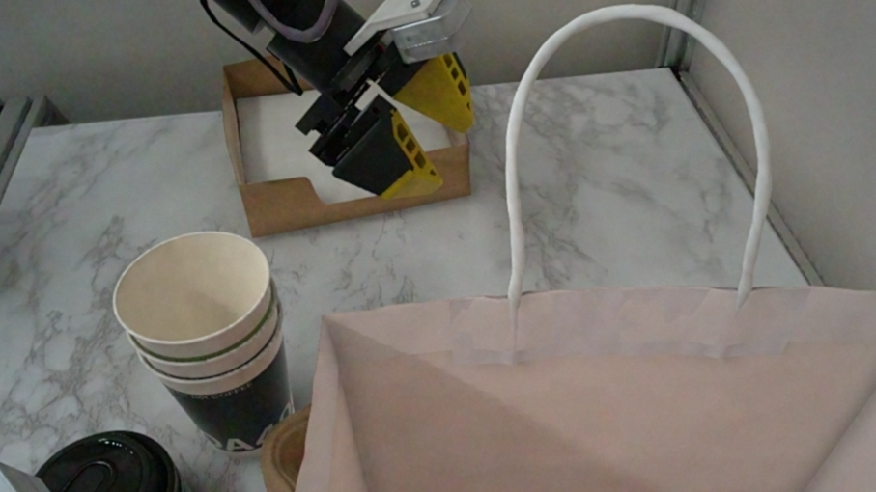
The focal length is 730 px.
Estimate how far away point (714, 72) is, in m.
0.812
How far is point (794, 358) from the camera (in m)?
0.277
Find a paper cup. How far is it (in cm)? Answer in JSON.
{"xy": [162, 303], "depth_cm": 45.8}
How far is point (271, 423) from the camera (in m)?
0.487
